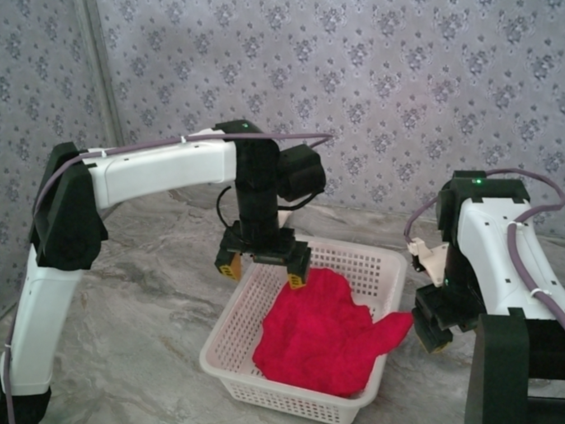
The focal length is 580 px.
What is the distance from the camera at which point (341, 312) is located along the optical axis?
94.8 centimetres

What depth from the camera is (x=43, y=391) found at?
0.759m

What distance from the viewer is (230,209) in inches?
53.90

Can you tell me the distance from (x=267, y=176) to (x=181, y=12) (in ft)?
2.140

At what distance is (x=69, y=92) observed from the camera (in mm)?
1295

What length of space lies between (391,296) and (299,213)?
41.5 cm

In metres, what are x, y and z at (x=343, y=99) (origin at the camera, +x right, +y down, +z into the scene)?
(0.131, -0.239, 1.240)

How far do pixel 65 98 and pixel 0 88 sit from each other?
0.617ft

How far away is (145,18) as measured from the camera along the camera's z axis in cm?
128.5

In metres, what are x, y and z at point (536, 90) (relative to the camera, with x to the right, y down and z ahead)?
(0.484, -0.231, 1.103)

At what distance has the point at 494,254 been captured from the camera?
1.562 ft

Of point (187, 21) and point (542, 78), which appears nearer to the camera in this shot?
point (542, 78)

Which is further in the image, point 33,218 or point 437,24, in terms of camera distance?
point 437,24

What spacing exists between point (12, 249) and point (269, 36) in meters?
0.691

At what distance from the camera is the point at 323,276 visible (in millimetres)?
1027

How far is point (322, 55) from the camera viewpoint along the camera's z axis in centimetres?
120.1

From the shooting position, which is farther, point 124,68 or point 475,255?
point 124,68

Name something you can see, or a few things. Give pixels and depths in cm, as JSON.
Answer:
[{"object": "white plastic basket", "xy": [258, 383], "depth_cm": 80.8}]
